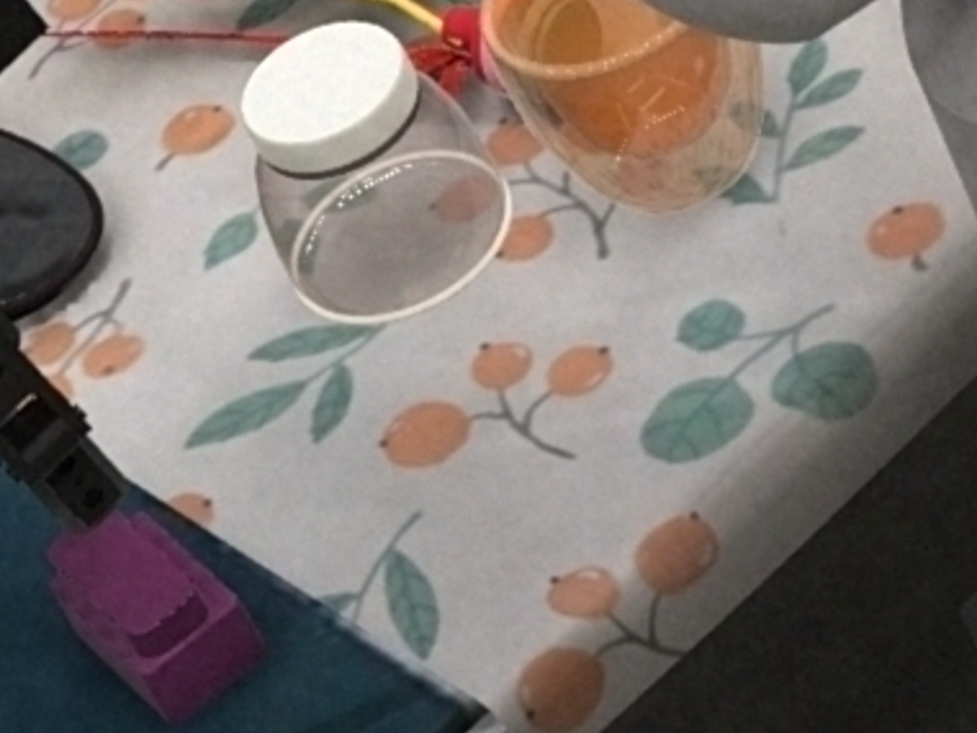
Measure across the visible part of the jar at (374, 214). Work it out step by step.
Actual size ≈ 7.3 cm
Endpoints: (283, 263), (490, 153)
Size in the image = √((490 − 283)² + (263 − 153)²) = 234 px
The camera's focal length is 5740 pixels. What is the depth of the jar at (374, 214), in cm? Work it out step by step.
Depth = focal length × actual size ÷ size in the image = 5740 × 7.3 ÷ 234 = 179.1 cm
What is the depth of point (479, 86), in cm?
185.9
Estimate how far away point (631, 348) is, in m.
1.744
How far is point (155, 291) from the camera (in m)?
1.840
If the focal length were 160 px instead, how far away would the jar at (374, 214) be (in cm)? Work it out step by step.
Depth = focal length × actual size ÷ size in the image = 160 × 7.3 ÷ 234 = 5.0 cm
